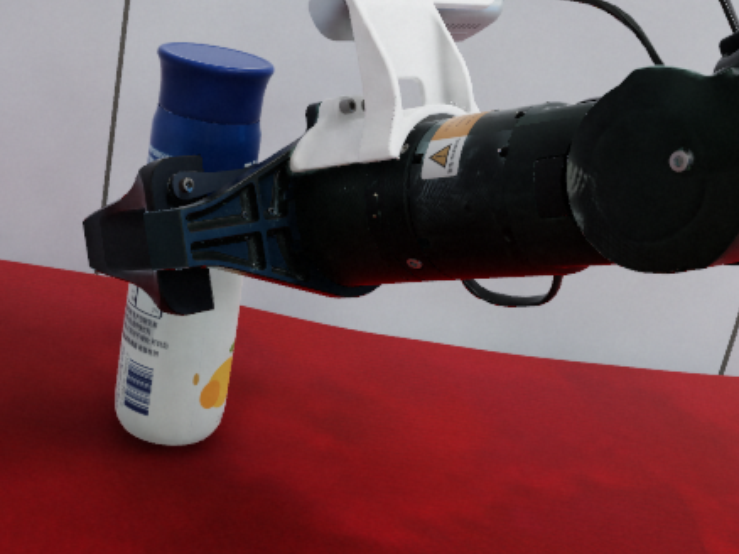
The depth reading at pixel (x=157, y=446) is 513 millimeters.
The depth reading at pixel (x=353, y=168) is 401 millimeters.
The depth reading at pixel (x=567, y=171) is 337 millimeters.
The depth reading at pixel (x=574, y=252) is 350 millimeters.
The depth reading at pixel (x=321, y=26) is 422 millimeters.
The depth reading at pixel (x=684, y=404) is 669 millimeters.
